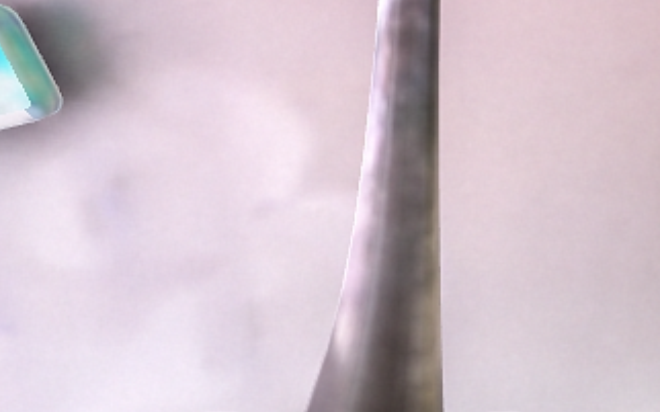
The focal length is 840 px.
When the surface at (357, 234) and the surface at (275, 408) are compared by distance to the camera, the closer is the surface at (357, 234).
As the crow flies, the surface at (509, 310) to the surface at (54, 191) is 0.09 m.
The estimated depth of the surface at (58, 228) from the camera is 0.16 m.
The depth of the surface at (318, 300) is 0.17 m.
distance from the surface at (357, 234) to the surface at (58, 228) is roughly 0.08 m
